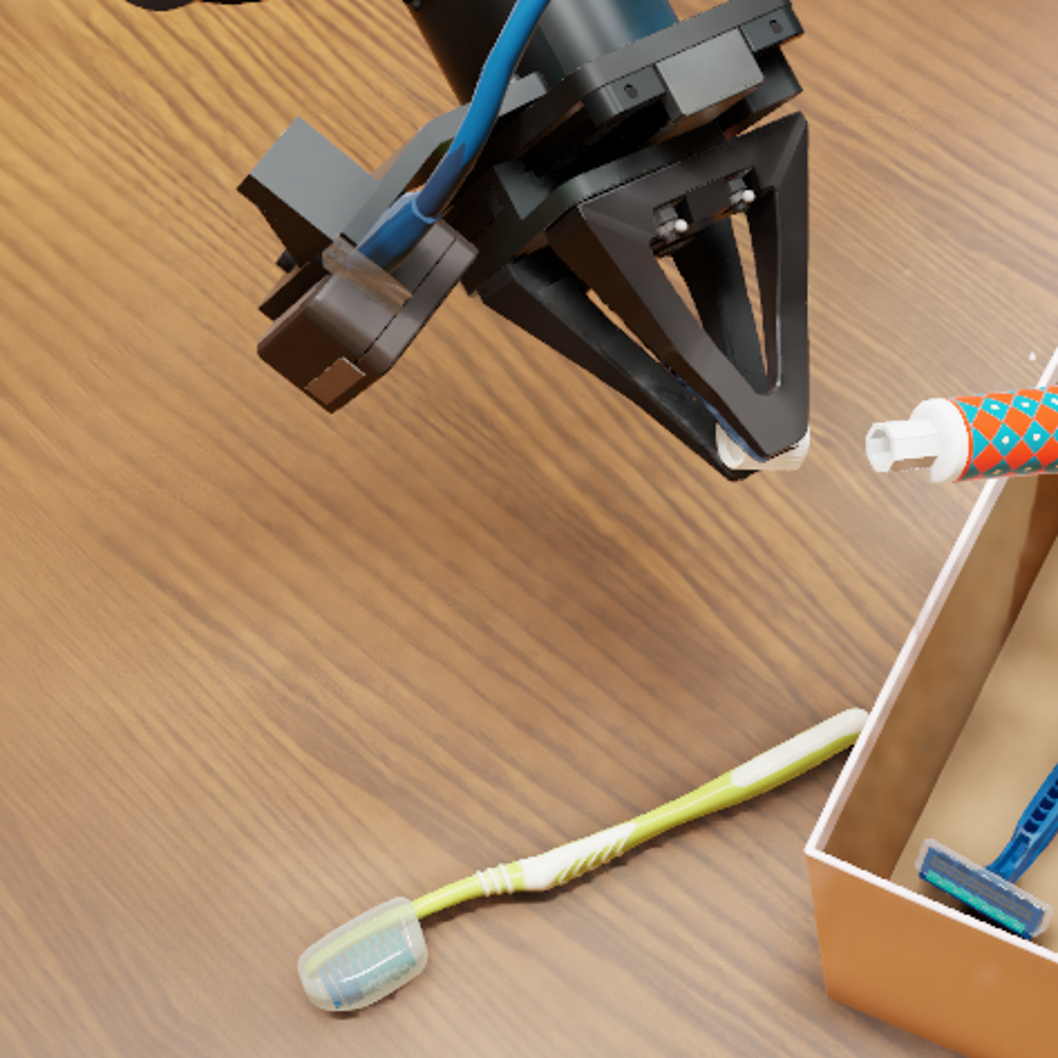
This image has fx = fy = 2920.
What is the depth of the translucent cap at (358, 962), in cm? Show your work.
Actual span ~ 3.8 cm
Edge pixels: (306, 993), (420, 928)
Span in the image = sqrt((420 - 306)**2 + (993 - 928)**2) = 131 px
Depth = focal length * actual span / span in the image = 2920 * 3.8 / 131 = 84.7 cm
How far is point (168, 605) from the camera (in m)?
0.951
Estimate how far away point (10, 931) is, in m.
0.893
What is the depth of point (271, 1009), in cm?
87.3
